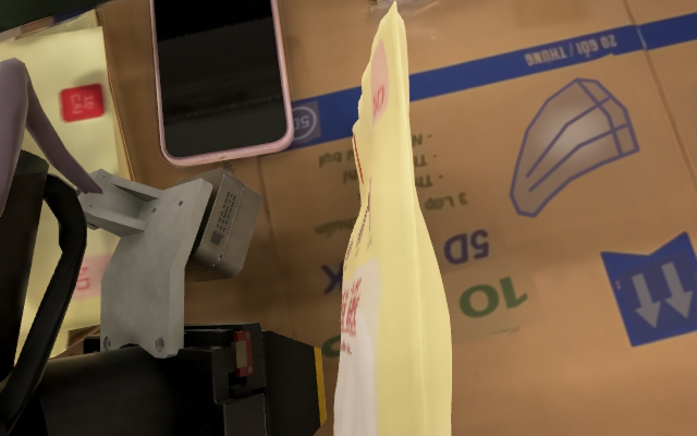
Input: Is the phone located at (196, 60) more distant from the camera than 17 centimetres?
Output: yes
Input: Depth-wise, which is further back, point (160, 321) or point (410, 368)?
Output: point (160, 321)
Input: So how far away from us is point (295, 368) in this picture, in centimetres?
Output: 23.1
Input: How far is point (58, 50) from me, looking through this camera, in centimetres?
Output: 28.4
Input: Which is nearer to the camera, would you say: point (211, 7) or point (358, 278)?
Output: point (358, 278)
Input: Compute the depth of point (383, 125) in camera coordinates. In centimetres, please.
Output: 17.2
